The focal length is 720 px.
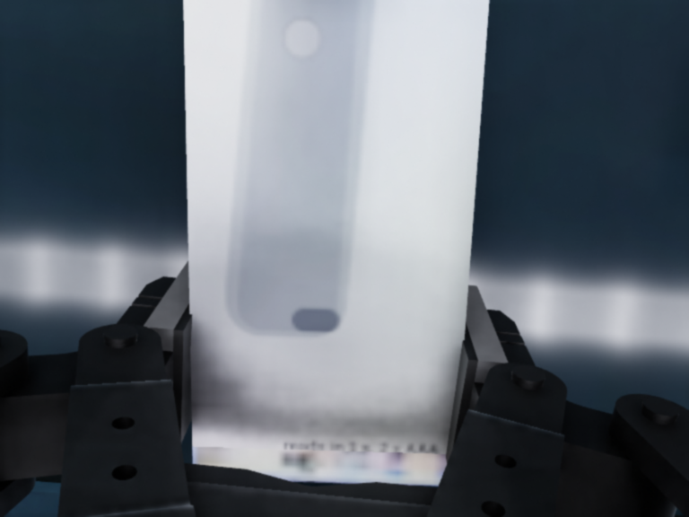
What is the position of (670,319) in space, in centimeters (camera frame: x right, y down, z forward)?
(8.9, 1.7, 19.7)

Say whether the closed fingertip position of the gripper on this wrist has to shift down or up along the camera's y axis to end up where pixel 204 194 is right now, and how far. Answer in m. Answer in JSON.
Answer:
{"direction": "up", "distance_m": 0.024}

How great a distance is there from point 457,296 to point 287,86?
0.045 m

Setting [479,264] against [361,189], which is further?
[479,264]

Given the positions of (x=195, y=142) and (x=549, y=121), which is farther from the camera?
(x=549, y=121)

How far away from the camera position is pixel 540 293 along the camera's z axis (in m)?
0.196

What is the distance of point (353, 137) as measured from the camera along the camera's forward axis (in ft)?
0.381

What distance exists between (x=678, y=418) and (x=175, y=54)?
142mm

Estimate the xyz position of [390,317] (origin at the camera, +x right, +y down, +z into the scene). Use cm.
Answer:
(0.8, 1.0, 12.3)

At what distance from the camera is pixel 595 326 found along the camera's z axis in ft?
0.650

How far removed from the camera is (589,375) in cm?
20.1

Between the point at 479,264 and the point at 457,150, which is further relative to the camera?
the point at 479,264

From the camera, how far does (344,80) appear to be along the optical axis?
0.114 meters

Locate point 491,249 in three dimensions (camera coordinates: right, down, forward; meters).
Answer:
(0.039, -0.003, 0.194)

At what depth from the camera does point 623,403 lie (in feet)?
0.352

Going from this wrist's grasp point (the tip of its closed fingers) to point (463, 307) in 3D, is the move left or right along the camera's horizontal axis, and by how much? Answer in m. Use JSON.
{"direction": "right", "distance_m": 0.023}

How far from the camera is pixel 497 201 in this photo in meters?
0.191

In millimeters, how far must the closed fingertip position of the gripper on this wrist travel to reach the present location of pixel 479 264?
60

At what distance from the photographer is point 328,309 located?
12.3 centimetres

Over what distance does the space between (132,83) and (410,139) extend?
98 mm

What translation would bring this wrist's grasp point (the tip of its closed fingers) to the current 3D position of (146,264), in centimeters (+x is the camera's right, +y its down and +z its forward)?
(-5.1, -1.2, 4.5)

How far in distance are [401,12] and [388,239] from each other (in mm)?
36

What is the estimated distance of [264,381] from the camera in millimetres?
126

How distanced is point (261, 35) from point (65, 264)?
0.111 meters

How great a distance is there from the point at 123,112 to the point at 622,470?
14.5cm
